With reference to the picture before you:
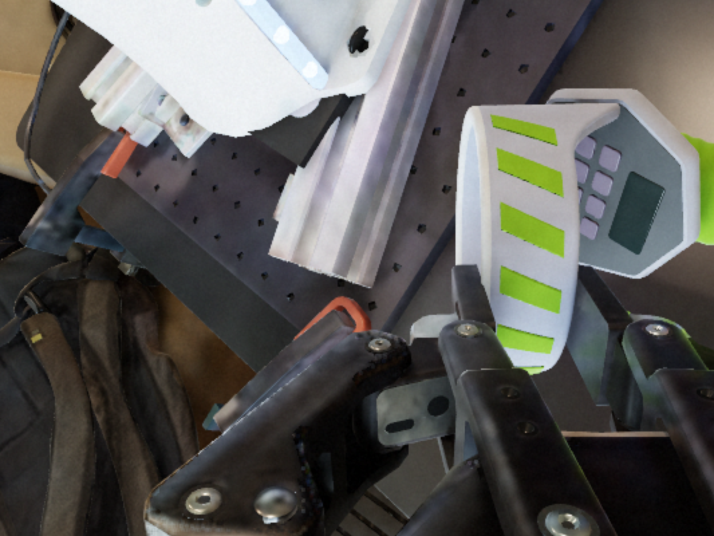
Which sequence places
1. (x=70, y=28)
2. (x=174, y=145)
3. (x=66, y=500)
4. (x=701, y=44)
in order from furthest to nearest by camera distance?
(x=70, y=28) > (x=66, y=500) > (x=174, y=145) > (x=701, y=44)

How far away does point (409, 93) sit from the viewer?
338 millimetres

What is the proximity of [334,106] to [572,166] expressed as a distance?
187 millimetres

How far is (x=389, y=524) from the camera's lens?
0.591 m

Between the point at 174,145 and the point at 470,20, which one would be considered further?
the point at 174,145

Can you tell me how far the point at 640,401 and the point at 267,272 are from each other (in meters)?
0.284

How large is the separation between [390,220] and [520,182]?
186mm

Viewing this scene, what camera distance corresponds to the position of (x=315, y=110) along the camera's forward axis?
324mm

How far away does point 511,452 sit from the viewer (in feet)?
0.263

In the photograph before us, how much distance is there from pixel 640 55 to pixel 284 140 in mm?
190

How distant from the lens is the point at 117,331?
75.8 cm

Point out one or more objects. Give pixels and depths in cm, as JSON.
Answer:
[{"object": "handheld gadget", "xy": [531, 208], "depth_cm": 14.9}]

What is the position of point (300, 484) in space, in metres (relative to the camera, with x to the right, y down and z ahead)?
(-0.007, 0.030, 0.085)

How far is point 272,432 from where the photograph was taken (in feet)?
0.313

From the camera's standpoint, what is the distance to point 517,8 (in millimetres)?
331

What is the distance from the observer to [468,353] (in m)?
0.114

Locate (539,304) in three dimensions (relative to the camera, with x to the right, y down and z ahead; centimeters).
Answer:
(4.7, 0.9, 15.2)

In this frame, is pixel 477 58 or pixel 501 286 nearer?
pixel 501 286
